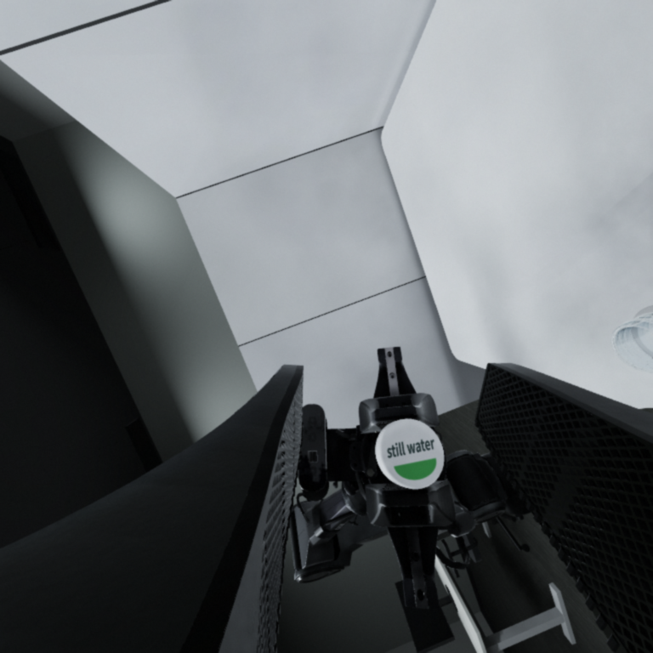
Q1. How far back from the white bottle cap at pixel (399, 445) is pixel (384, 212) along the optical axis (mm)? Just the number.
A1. 615

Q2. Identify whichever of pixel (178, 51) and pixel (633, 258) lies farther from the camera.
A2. pixel (178, 51)

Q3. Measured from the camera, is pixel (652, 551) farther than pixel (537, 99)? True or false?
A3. false

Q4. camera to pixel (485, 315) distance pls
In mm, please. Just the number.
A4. 549

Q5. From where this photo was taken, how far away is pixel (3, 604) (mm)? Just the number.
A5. 18

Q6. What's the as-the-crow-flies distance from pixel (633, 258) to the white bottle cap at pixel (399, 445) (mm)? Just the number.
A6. 330

